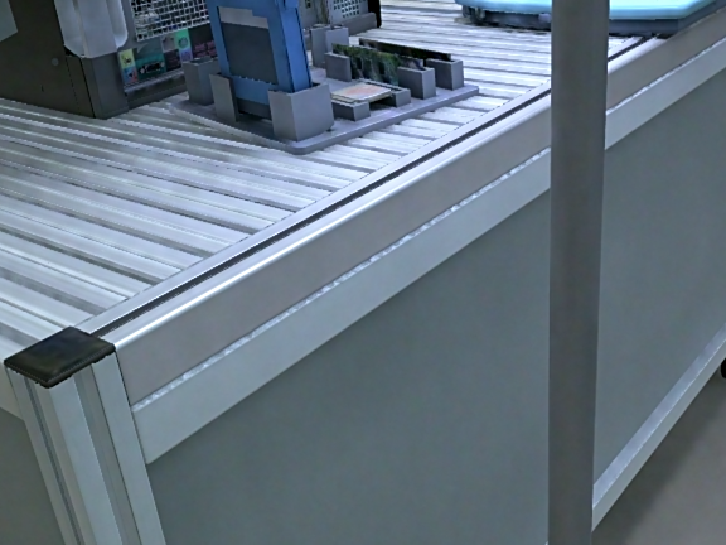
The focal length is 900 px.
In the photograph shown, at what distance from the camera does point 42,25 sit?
872 millimetres

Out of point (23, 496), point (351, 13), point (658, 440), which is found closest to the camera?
point (23, 496)

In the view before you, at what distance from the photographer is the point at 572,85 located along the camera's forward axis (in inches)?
14.51

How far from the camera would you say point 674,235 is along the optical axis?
45.28 inches

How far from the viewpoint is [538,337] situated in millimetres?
905

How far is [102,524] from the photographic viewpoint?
497 mm

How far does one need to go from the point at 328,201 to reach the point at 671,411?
31.53 inches

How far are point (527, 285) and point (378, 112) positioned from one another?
0.223 m

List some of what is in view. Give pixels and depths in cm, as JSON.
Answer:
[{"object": "ram stick", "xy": [366, 70], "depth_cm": 86.8}, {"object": "grey parts holder tray", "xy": [206, 85], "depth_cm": 84.9}]

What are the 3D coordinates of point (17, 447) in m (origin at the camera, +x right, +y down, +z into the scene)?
(-0.213, 0.107, 0.567)

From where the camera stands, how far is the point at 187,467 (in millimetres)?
563

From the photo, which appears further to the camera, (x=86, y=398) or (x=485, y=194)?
(x=485, y=194)

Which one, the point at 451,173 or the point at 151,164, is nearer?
the point at 451,173

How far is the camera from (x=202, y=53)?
95.4 cm

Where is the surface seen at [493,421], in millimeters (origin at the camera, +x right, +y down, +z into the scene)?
(126, 145, 868)

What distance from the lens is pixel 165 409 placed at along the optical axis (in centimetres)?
51.4

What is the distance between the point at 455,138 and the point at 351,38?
16.49 inches

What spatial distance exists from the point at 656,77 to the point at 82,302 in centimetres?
67.0
